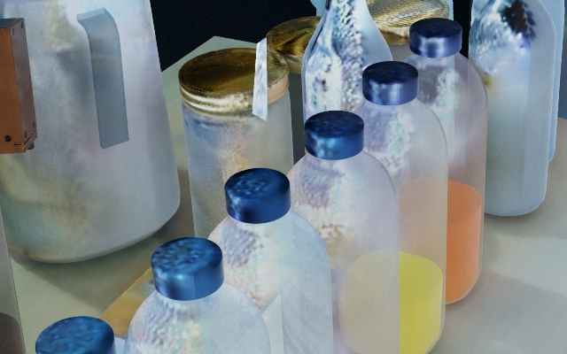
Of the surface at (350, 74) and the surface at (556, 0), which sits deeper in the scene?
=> the surface at (556, 0)
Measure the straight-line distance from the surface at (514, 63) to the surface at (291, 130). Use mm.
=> approximately 195 millimetres
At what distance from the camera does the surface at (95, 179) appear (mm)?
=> approximately 1021 millimetres
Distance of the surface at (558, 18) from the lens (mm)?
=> approximately 1079 millimetres
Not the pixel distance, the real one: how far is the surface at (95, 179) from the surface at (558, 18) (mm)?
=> approximately 435 millimetres
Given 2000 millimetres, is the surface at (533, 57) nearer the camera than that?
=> yep
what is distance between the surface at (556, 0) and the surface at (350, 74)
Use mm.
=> approximately 255 millimetres
